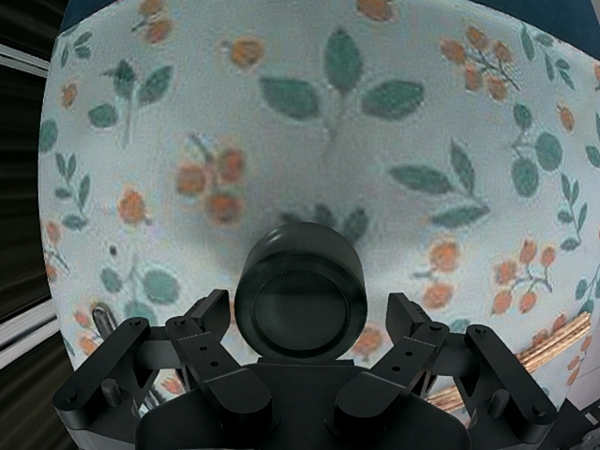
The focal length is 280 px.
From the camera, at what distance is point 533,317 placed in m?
0.176

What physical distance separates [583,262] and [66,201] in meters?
0.464

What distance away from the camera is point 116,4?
150 millimetres

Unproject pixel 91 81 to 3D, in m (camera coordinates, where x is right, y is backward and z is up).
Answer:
(-0.167, -0.161, 0.115)

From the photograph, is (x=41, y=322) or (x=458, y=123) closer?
(x=458, y=123)

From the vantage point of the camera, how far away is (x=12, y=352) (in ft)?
0.800

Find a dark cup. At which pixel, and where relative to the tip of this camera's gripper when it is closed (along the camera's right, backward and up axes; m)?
(292, 311), offset (-0.008, 0.017, 0.002)

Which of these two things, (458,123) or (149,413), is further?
(458,123)

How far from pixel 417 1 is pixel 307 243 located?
18.8cm

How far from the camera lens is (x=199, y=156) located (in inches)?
6.60

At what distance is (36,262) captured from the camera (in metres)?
0.356

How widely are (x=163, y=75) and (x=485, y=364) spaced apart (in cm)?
23.3

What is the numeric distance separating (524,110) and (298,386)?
9.06 inches

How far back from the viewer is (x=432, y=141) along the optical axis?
0.160 metres

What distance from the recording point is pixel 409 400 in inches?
2.37

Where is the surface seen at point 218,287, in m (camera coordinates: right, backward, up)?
(-0.054, -0.180, -0.042)

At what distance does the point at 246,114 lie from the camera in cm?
16.3

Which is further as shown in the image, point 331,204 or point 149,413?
point 331,204
